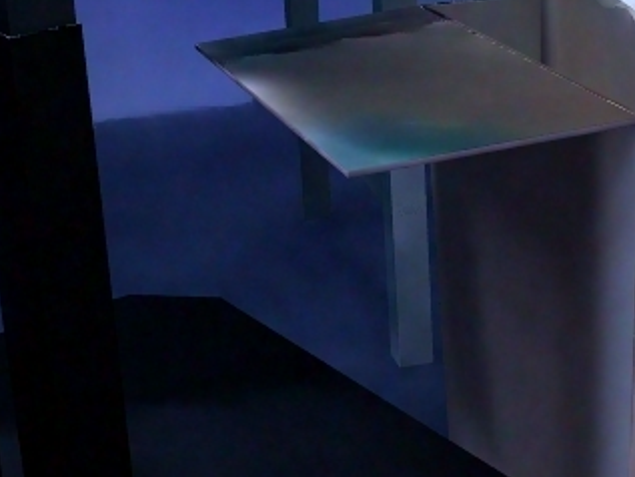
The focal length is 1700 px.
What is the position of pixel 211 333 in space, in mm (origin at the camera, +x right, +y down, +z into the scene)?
(-91, 82, 1458)

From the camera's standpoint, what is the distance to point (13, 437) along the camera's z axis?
4.273 ft

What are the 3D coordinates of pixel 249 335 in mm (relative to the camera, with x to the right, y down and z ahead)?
(-58, 83, 1450)

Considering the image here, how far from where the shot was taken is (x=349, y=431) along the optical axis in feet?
4.200

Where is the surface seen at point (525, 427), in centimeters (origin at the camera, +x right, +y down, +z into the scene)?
(16.0, 14.5, 131.2)

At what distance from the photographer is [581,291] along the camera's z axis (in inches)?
46.33

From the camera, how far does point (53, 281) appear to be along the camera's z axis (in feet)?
3.638

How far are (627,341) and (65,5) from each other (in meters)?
0.425

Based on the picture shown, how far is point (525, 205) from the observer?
1.247 m

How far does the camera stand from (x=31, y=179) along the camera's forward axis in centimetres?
107.9

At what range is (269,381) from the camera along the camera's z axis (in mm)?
1366

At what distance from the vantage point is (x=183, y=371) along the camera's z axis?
139.2 cm

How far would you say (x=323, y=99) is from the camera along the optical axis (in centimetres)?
117.3

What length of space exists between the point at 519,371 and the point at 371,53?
0.269 meters
